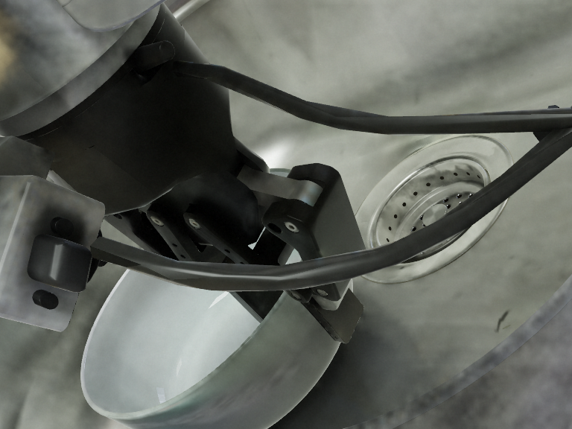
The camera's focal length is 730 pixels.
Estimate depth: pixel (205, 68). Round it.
Roughly 0.22 m
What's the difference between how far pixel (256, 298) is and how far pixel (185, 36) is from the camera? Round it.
Roughly 0.10 m
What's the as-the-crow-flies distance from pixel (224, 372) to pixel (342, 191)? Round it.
Roughly 0.12 m
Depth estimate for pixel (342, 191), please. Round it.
Roughly 0.28 m
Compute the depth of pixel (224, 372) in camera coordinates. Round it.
Roughly 0.35 m
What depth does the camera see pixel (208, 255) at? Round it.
Roughly 0.34 m
